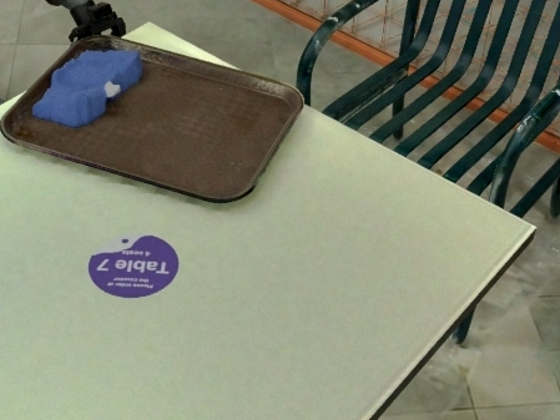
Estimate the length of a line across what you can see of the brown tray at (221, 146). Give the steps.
True size ≈ 41.3 cm
Edge pixels: (37, 80), (276, 151)
Size in pixels = √((276 - 37)² + (151 - 80)²) = 249 px
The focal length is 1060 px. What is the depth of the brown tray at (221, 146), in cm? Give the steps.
Depth = focal length · true size / size in pixels = 1060 · 41.3 / 249 = 175.8 cm
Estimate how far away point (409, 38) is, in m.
2.624
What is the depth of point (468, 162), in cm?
223.5
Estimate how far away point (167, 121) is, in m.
1.709
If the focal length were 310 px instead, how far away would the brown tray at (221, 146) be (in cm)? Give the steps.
Depth = focal length · true size / size in pixels = 310 · 41.3 / 249 = 51.4 cm
